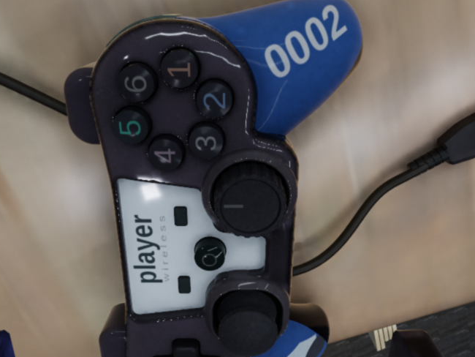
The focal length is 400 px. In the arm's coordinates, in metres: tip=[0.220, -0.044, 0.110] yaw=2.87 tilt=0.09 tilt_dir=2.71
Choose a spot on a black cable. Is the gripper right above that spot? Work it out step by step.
Black cable: pixel (397, 178)
Where the gripper would land: (203, 262)
Offset right in the image: about 0.080 m
Offset up in the image: about 0.009 m
Image right, in the arm's axes = (cos(yaw), sin(yaw)) = (cos(2.87), sin(2.87)) = (-0.963, 0.268)
Image up, in the arm's axes = (-sin(yaw), cos(yaw)) = (-0.268, -0.963)
Move = offset right * image right + offset up * image up = 0.080 * (-0.963, 0.268) + 0.009 * (-0.268, -0.963) = (-0.079, 0.013) m
Target = tip + move = (0.220, -0.044) + (-0.079, 0.013) = (0.141, -0.031) m
Length of the move = sqrt((-0.079)^2 + 0.013^2) = 0.080 m
Lined up (within 0.02 m)? 0.080 >= 0.02, so no
